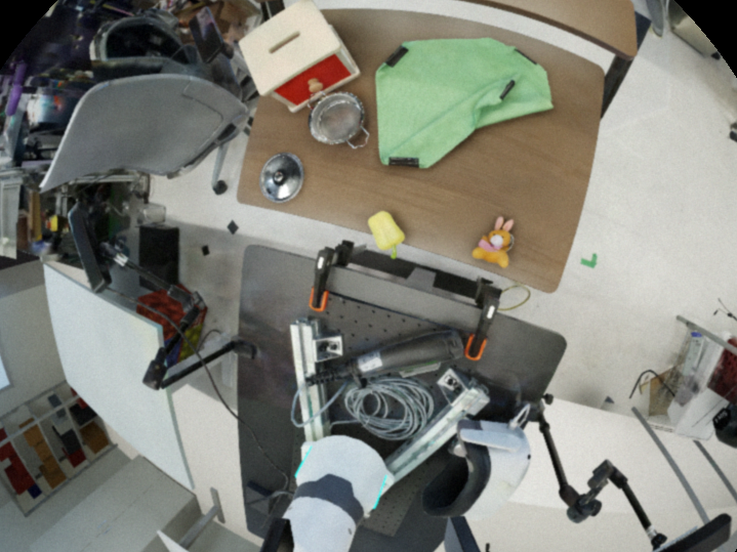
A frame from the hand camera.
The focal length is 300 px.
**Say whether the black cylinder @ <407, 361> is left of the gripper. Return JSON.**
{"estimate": false}

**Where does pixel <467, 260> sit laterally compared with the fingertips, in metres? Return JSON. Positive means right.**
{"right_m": 0.165}

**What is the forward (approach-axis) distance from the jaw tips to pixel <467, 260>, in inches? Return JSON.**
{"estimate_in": 13.9}

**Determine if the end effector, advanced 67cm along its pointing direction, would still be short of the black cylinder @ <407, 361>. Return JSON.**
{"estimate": false}

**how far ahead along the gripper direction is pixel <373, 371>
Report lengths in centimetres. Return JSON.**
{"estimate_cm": 33.6}

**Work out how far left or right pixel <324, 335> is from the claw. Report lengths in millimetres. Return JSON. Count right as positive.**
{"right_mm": -71}

